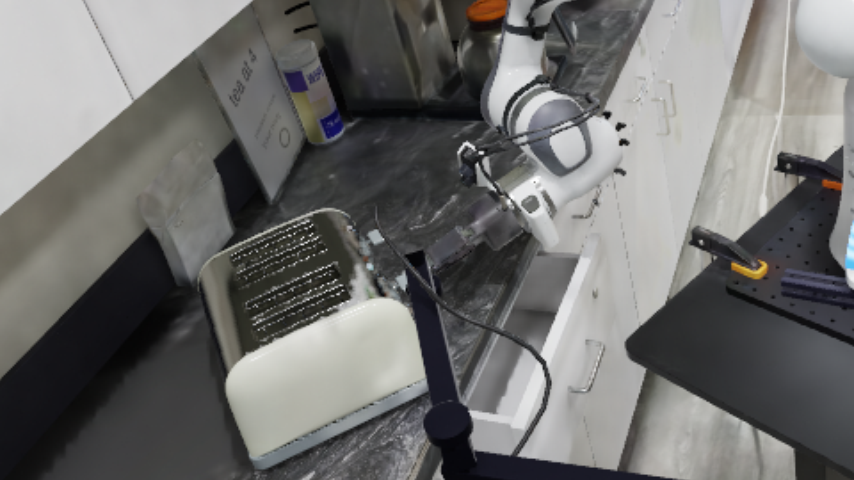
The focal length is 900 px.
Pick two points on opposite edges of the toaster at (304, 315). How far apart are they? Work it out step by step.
Physical span ≈ 30.0 cm
Edges: (268, 230), (353, 426)
Apparent span = √((353 - 268)² + (426 - 230)²) = 214 px
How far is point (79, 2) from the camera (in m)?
0.988
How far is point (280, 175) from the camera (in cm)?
172.4
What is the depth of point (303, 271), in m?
1.169
